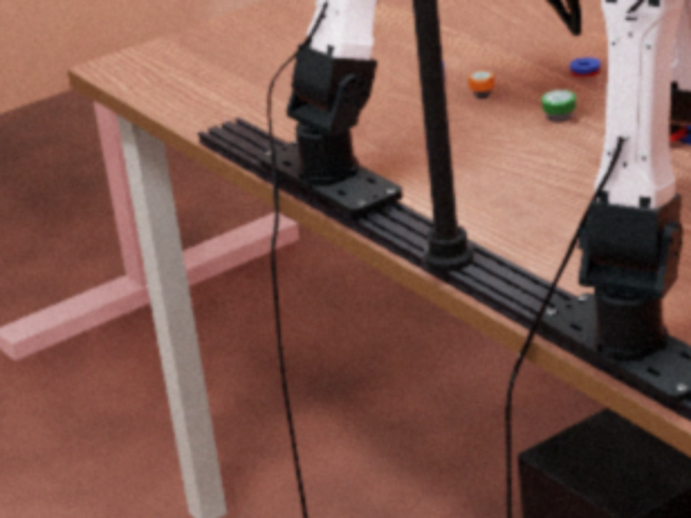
1. i need the depth for point (158, 292)
2.78 m.
2. Point (131, 30) nearer to the lens than point (315, 247)? (Y/N)
Y.
3. Does point (624, 265) lie beyond 0.9 m of the camera? (Y/N)
Y.
4. What's the as-the-crow-flies distance from point (268, 229) to point (200, 270)?
0.17 m.
5. What distance separates point (37, 469) from the camera?
3.14 m.
6. What depth does the camera see point (200, 270) at?
3.64 m.
